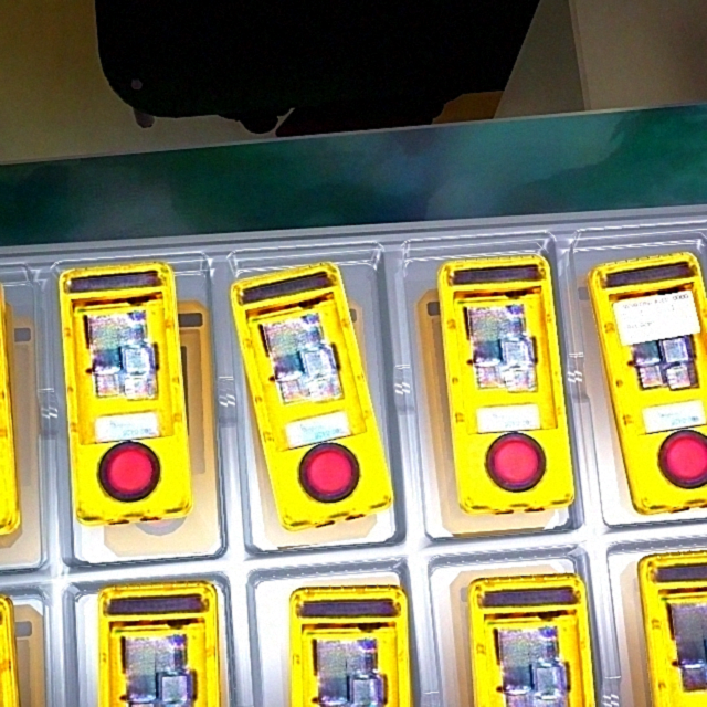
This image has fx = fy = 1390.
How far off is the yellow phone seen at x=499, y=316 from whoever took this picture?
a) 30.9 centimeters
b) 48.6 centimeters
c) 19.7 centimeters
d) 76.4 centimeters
d) 76.4 centimeters
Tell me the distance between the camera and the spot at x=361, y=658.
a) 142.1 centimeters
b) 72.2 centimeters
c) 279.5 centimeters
b) 72.2 centimeters
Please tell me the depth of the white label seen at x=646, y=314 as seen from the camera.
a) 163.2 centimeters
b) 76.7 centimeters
b) 76.7 centimeters
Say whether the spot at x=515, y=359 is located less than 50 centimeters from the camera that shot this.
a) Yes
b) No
b) No
